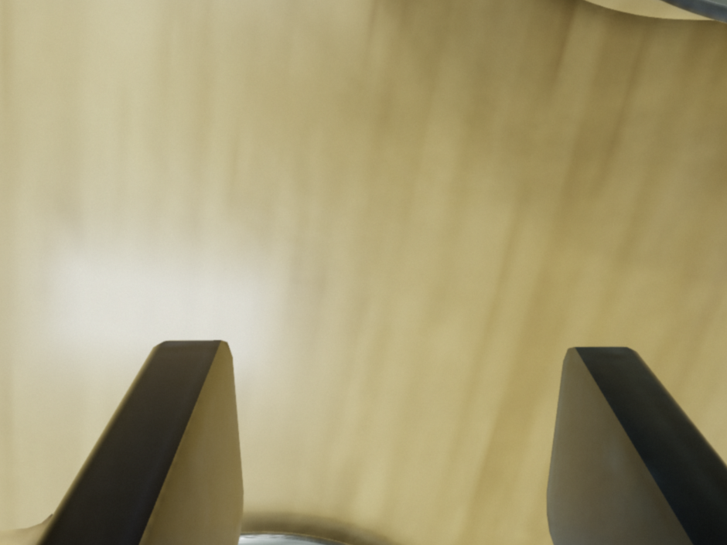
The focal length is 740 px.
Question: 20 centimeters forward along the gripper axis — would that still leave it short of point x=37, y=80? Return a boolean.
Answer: False

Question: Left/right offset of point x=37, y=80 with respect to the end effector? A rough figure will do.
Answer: That's 7 centimeters to the left.

